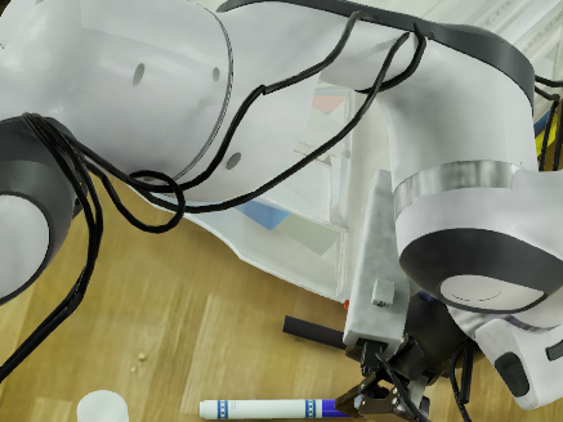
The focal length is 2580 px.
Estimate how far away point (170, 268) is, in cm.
204.4
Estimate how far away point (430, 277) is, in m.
1.645
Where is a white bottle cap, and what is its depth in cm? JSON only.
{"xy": [108, 418], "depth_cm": 172.2}
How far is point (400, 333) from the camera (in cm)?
172.8
